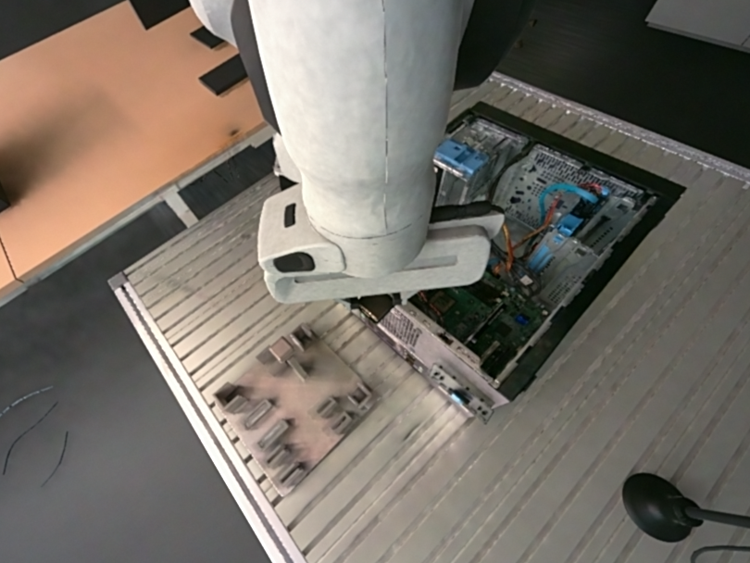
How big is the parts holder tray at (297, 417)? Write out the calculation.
Physical size ~ 22.2 cm
Edge pixels: (246, 448), (338, 355)
Size in the image = sqrt((338 - 246)**2 + (448 - 355)**2) = 131 px
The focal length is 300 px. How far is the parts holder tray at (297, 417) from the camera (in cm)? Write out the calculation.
Distance from the camera = focal length * physical size / size in the image = 300 * 22.2 / 131 = 50.8 cm
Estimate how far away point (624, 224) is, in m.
0.48
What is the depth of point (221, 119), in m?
1.03
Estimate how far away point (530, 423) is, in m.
0.48
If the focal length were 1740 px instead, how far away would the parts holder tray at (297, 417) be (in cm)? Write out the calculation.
Distance from the camera = focal length * physical size / size in the image = 1740 * 22.2 / 131 = 294.9 cm
